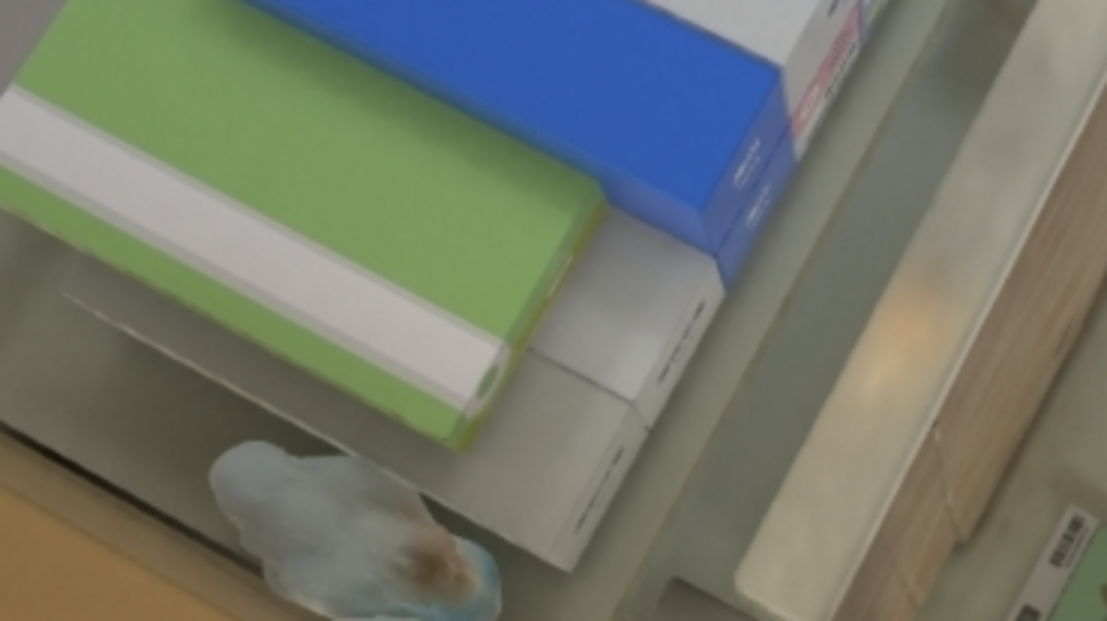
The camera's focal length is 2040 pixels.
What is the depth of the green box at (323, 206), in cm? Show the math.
Actual size ≈ 19.5 cm
Edge pixels: (33, 50), (539, 323)
Apparent size = sqrt((539 - 33)^2 + (323 - 50)^2) = 575 px
Depth = focal length * actual size / apparent size = 2040 * 19.5 / 575 = 69.2 cm
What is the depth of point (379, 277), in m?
0.645
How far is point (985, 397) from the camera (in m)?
0.877
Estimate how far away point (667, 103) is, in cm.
63.6
